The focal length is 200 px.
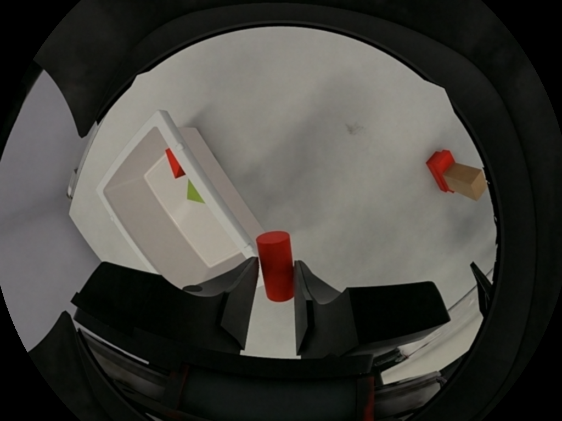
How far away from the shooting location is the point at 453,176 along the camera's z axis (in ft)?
0.542

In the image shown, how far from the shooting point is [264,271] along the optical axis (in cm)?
13.9

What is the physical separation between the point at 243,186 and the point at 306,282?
159mm

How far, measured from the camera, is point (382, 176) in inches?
8.49

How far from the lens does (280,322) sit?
1.000ft

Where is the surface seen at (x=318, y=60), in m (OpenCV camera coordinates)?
(0.041, -0.165, 0.174)

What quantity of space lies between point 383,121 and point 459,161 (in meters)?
0.140

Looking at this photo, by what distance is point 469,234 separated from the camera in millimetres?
236

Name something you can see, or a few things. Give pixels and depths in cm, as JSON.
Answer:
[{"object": "tan wood block", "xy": [473, 188], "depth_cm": 13.7}, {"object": "red block", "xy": [274, 248], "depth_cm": 13.1}]

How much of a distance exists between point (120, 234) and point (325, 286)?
0.343 meters

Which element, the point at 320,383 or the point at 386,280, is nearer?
the point at 320,383

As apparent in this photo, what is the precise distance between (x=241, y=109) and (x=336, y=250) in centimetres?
20.7

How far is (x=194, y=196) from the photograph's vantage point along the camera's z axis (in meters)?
0.218

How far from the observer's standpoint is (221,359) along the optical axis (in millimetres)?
22

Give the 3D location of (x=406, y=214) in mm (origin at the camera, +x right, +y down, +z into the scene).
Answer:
(167, 5, 230)

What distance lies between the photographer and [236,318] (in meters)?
0.083

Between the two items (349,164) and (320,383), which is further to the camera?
(349,164)

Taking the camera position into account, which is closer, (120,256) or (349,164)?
(349,164)
